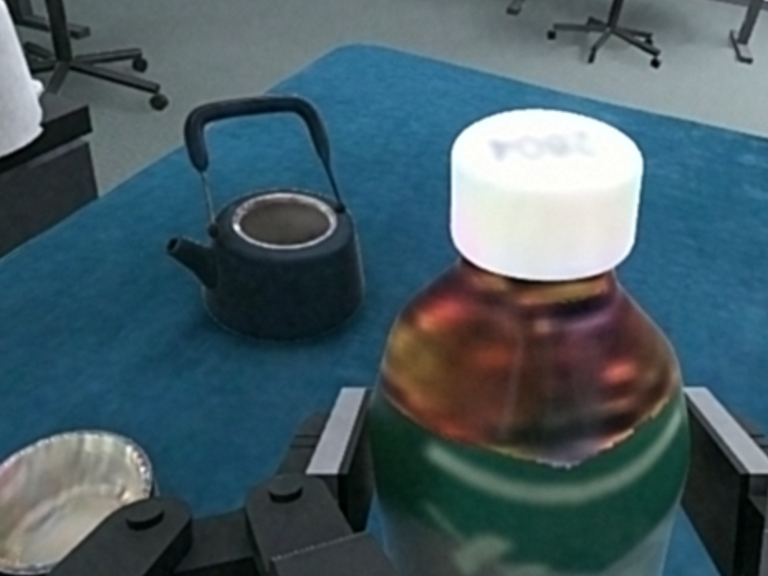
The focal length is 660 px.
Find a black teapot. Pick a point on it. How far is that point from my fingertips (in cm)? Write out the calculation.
Where the fingertips would meet: pixel (522, 432), depth ≈ 14.4 cm
Black teapot: pixel (295, 288), depth ≈ 36.5 cm
Ahead = object depth − fingertip depth = 36.5 − 14.4 = 22.1 cm
Right of the fingertips ≈ -10.4 cm
Down from the fingertips ≈ -1.3 cm
Total distance = √(ahead² + right² + down²) = √(22.1² + (-10.4)² + (-1.3)²) = 24.5 cm
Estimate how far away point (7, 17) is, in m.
0.500
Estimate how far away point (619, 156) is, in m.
0.100
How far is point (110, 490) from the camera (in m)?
0.283
